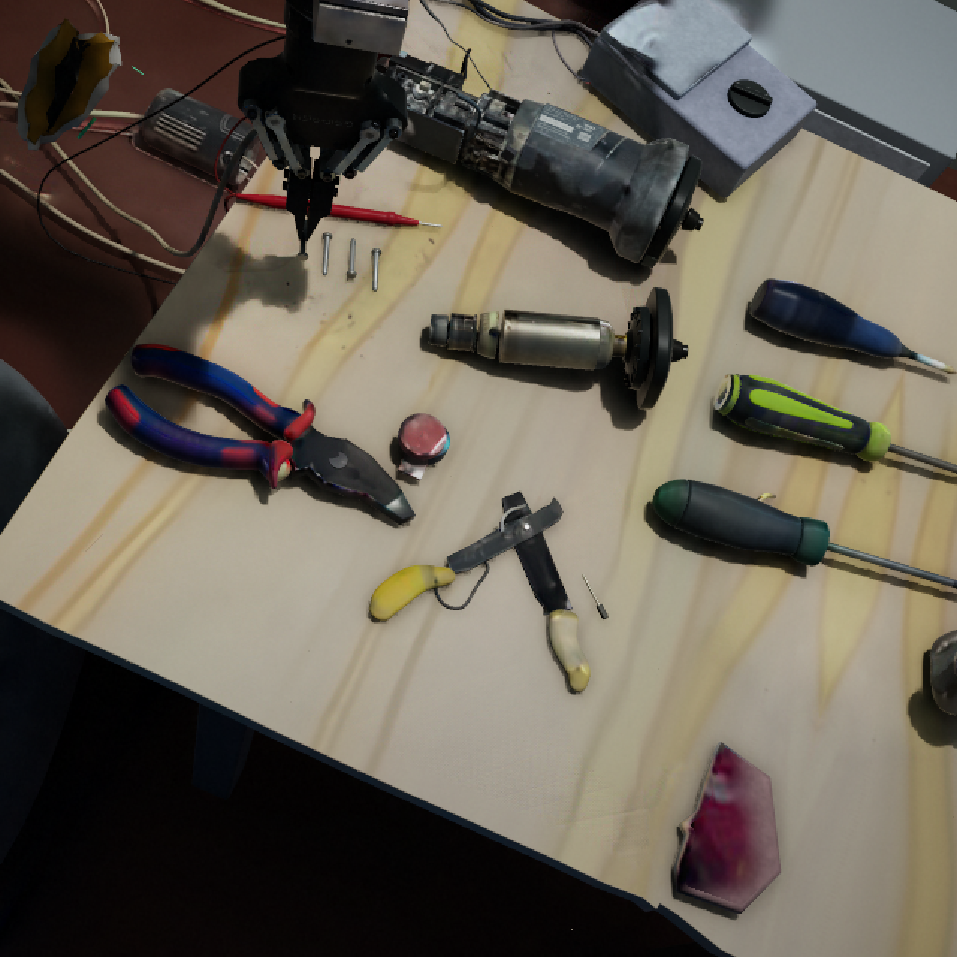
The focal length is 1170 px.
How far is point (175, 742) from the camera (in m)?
1.117
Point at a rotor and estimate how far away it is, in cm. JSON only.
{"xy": [565, 343], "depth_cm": 75.4}
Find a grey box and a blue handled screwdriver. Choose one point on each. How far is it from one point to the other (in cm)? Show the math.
Grey box: at (733, 130), depth ≈ 86.6 cm
Blue handled screwdriver: at (793, 299), depth ≈ 81.7 cm
Gap across the image ≈ 13.6 cm
Depth gap = 86.6 - 81.7 = 4.9 cm
Distance = sqrt(gap across the image^2 + depth gap^2) = sqrt(13.6^2 + 4.9^2) = 14.5 cm
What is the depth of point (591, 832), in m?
0.663
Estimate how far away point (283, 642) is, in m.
0.668
